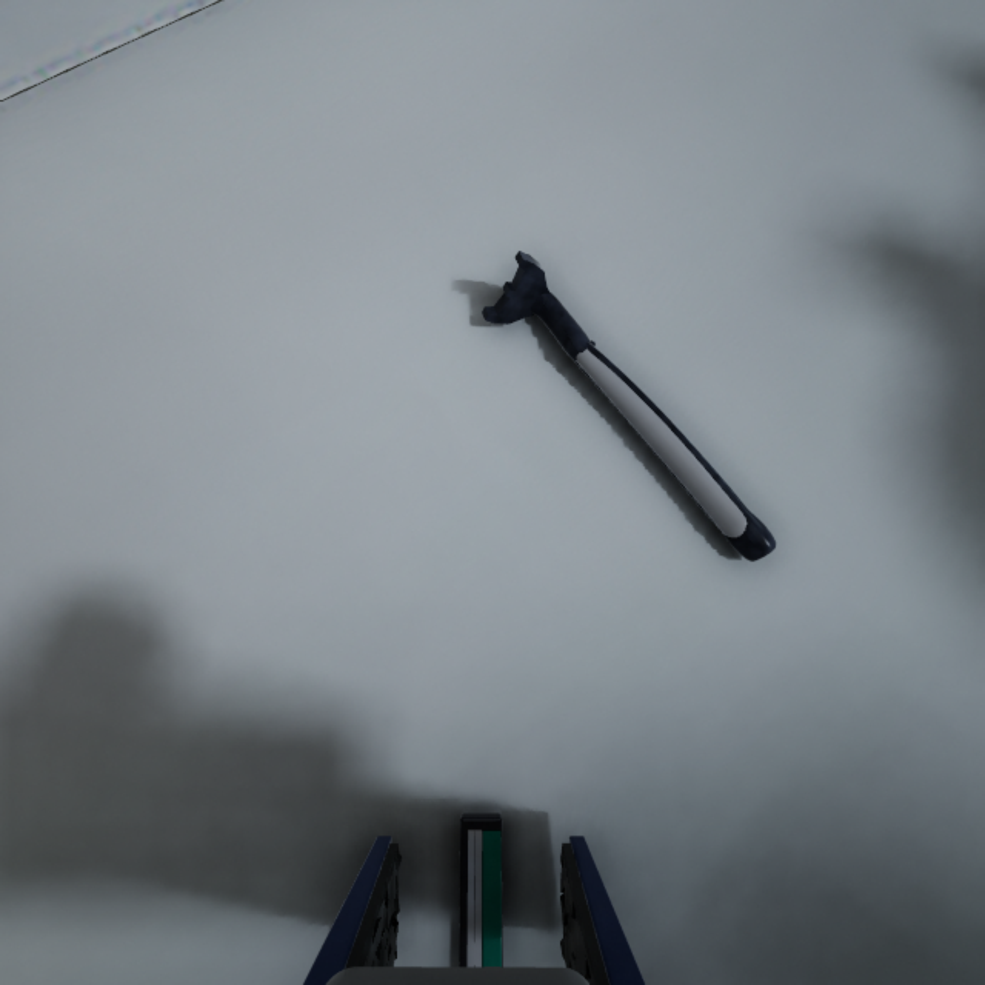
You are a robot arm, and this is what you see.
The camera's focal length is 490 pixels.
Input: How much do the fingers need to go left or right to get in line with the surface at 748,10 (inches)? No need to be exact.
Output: 4 to the right
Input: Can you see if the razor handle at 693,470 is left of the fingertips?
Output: no
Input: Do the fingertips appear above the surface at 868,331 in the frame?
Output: no
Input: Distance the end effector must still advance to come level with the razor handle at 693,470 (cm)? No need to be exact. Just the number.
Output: 1
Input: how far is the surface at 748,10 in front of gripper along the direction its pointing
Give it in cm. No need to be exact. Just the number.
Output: 4
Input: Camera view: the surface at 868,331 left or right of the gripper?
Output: right
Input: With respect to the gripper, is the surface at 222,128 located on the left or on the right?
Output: left
